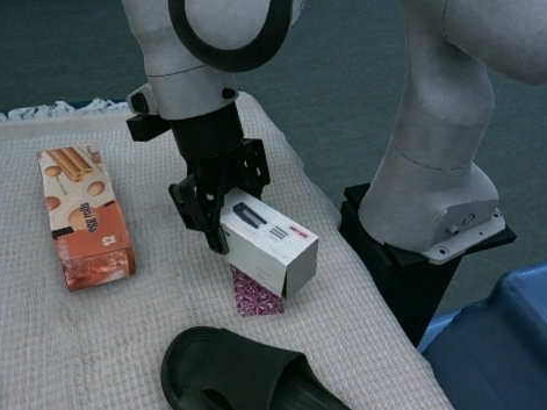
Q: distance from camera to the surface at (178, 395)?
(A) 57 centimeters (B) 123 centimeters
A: A
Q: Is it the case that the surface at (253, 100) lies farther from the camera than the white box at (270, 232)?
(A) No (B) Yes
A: B
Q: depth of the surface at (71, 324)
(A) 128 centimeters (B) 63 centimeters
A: B
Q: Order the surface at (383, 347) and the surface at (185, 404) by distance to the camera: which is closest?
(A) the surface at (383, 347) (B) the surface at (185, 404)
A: B
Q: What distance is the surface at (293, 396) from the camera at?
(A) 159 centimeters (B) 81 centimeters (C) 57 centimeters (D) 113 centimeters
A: C
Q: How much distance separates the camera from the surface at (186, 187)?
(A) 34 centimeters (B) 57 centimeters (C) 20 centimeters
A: B
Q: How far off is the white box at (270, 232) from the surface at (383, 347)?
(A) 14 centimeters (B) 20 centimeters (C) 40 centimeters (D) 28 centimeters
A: B
